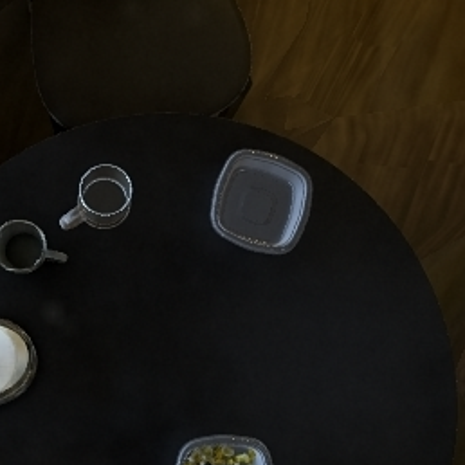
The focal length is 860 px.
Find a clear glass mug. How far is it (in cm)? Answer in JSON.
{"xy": [103, 208], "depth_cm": 154.6}
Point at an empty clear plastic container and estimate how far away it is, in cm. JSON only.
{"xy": [269, 217], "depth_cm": 160.1}
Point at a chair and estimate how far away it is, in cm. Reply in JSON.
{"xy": [110, 54], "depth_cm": 187.6}
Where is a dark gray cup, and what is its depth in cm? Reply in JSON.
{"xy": [13, 237], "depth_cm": 152.9}
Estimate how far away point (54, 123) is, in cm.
189.6
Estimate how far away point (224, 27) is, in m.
1.918
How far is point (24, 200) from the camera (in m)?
1.547
